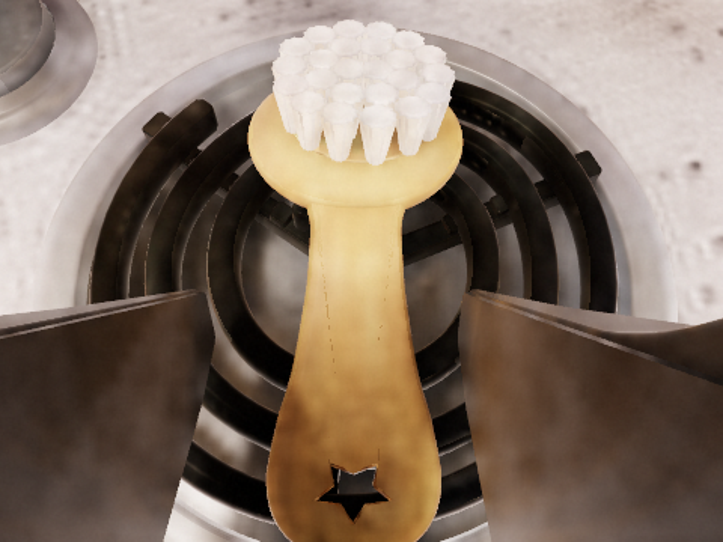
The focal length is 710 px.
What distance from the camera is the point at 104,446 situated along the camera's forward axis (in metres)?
0.076

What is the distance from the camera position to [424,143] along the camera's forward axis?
0.130 meters

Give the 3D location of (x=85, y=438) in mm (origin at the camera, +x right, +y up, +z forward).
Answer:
(-28, -17, 71)

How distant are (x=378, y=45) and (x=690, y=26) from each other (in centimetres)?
10.2

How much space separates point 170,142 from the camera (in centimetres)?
15.0

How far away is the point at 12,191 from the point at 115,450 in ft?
0.361

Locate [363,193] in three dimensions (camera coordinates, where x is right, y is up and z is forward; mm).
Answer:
(0, 14, 123)

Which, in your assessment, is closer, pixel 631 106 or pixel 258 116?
pixel 258 116

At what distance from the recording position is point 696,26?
0.607 feet

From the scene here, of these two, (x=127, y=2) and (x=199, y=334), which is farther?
(x=127, y=2)

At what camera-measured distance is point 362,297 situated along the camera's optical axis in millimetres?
119

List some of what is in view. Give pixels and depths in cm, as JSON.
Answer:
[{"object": "yellow brush", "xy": [375, 134], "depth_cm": 11.8}]

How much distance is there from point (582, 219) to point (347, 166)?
1.98 inches

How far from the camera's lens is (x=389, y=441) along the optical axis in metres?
0.115

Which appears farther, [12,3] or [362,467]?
[12,3]

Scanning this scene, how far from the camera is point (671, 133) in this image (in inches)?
6.73

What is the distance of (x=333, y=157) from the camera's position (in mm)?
125

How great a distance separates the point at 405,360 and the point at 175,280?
50 millimetres
